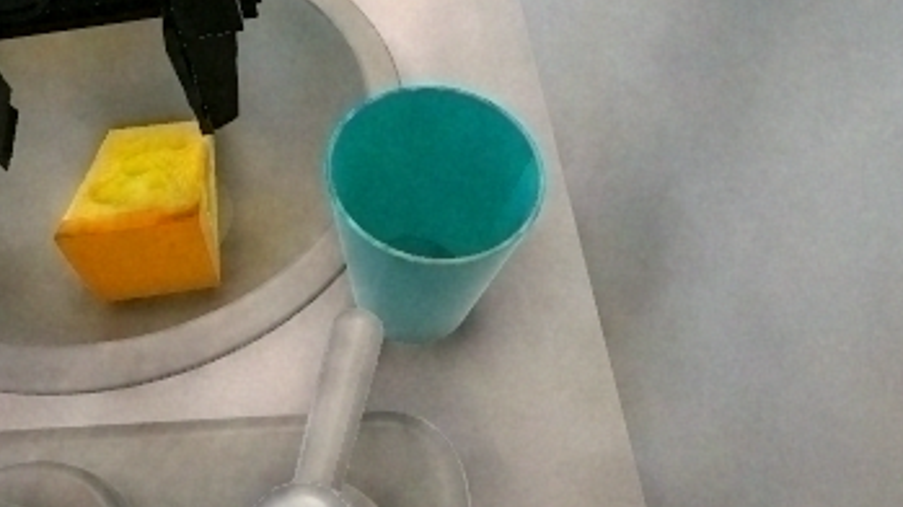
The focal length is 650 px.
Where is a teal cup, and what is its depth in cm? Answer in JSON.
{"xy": [435, 148], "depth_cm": 14.1}
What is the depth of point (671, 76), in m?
0.12
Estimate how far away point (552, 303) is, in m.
0.16
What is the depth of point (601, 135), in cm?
15.6
